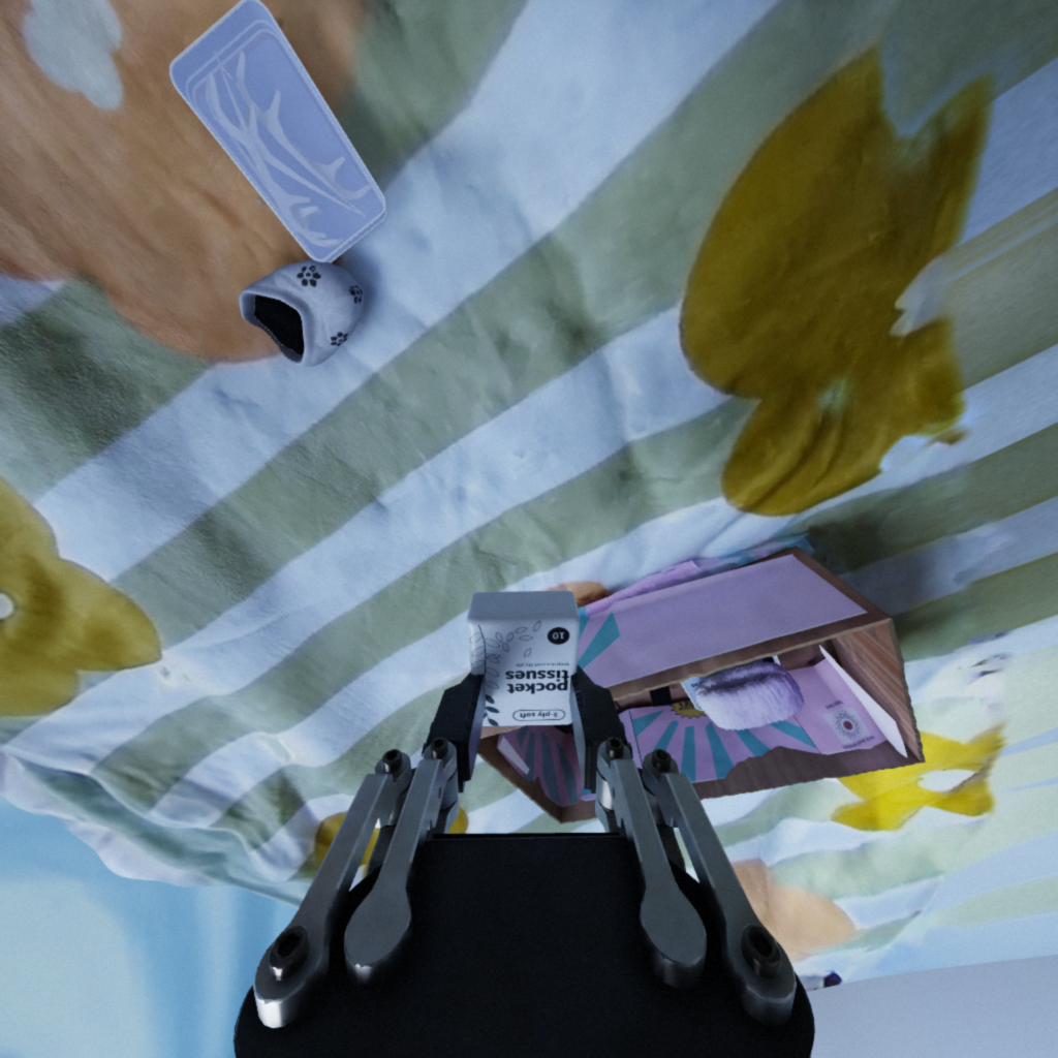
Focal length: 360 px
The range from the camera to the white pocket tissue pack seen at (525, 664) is 15.2 centimeters.
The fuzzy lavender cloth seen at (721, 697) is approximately 5.5 centimeters in width.
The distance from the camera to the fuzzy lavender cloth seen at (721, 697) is 31.3 centimeters.
